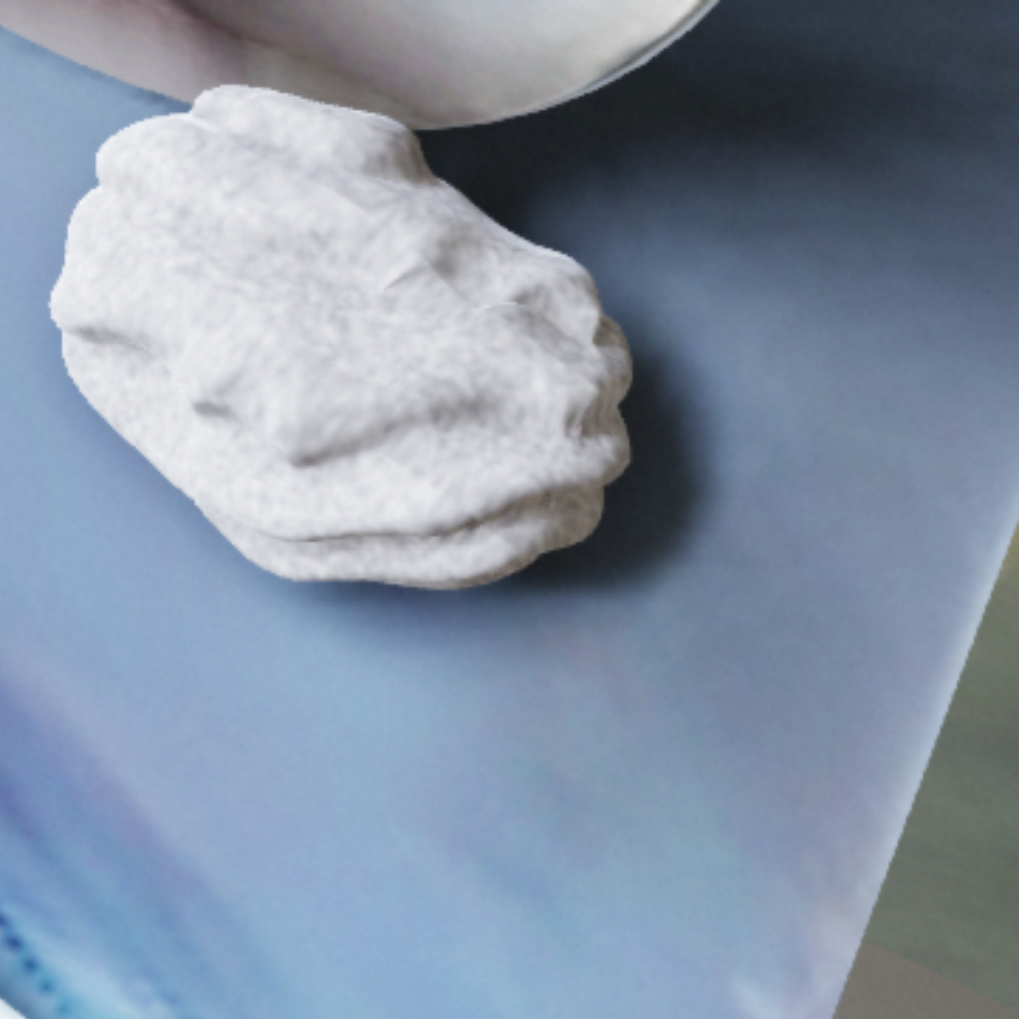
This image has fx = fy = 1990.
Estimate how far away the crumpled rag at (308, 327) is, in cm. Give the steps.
Actual size ~ 13.3 cm
Edges: (96, 160), (578, 541)
Size in the image = sqrt((578 - 96)**2 + (541 - 160)**2) = 614 px
Distance = focal length * actual size / size in the image = 1990 * 13.3 / 614 = 43.1 cm
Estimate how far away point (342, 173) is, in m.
0.423
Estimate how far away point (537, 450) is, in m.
0.415
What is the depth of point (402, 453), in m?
0.412
